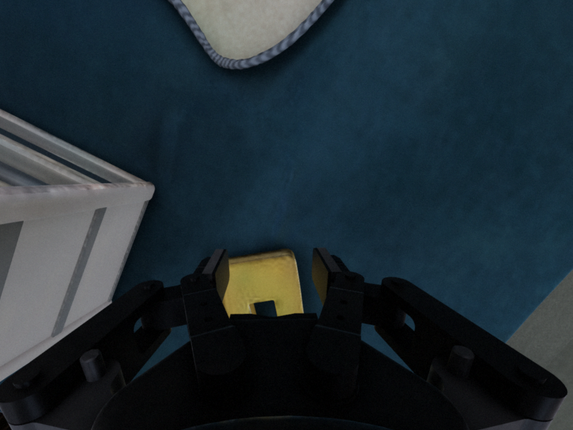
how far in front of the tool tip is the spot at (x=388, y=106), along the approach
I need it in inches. 3.4 in
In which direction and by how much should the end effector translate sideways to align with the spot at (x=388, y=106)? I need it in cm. Right 9.7 cm
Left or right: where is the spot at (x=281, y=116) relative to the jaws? Right
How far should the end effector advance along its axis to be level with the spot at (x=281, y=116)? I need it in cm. 8.8 cm
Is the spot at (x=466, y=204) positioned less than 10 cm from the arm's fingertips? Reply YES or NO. NO
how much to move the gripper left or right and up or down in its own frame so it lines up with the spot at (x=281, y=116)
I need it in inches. Right 0.4 in / up 3.7 in
